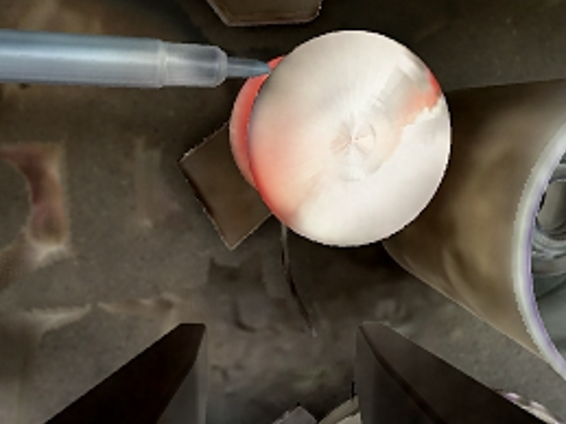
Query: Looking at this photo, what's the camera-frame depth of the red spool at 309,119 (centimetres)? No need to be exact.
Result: 14 centimetres.
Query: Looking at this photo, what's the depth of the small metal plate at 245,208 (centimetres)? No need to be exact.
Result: 21 centimetres.
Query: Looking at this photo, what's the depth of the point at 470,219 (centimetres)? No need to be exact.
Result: 15 centimetres.
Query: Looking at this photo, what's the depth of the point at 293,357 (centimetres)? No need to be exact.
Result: 23 centimetres.
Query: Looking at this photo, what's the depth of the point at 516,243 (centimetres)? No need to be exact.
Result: 13 centimetres.
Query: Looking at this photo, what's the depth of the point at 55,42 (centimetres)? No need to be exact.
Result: 11 centimetres.
